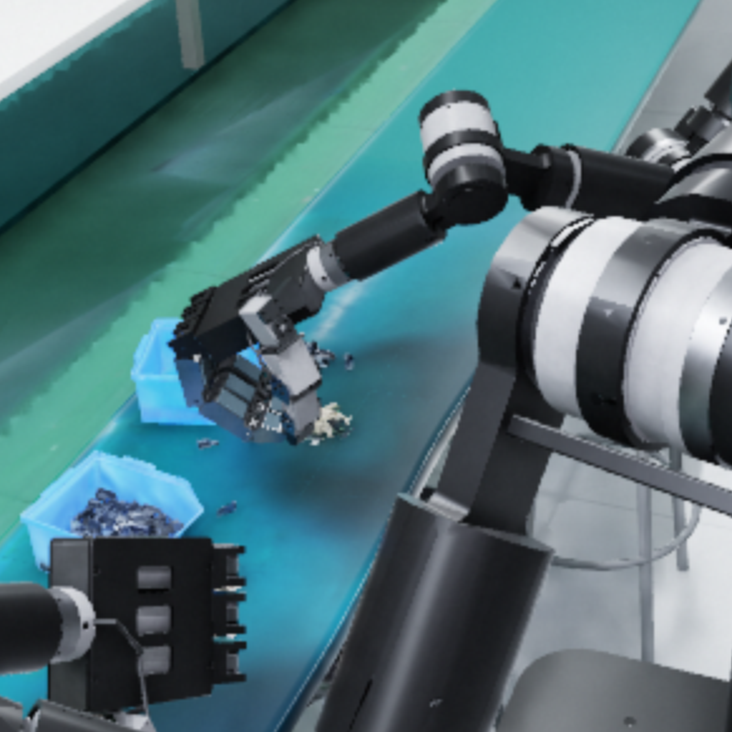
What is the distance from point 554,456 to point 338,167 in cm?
84.2

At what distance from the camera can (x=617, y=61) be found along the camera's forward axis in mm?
2471

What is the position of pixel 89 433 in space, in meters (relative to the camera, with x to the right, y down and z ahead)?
(-0.311, 0.076, 1.624)

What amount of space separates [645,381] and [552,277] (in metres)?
0.07

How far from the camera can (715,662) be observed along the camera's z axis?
229.6cm

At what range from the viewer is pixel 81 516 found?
143.1 cm

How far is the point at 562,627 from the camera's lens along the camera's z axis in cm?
237.6

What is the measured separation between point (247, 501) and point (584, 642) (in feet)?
3.37

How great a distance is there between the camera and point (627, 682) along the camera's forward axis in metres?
1.71

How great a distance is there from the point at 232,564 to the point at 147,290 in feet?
3.25

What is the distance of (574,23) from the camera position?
264.0 cm

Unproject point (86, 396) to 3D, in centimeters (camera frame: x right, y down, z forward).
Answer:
(-32.7, 3.5, 169.1)

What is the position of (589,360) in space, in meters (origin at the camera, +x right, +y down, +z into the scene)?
(0.098, -0.002, 0.647)

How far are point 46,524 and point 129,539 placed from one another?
1.667ft

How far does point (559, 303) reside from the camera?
66.1cm

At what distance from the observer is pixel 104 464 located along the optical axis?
144.5cm

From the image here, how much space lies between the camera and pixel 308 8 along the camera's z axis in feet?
9.30

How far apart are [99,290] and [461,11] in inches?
45.94
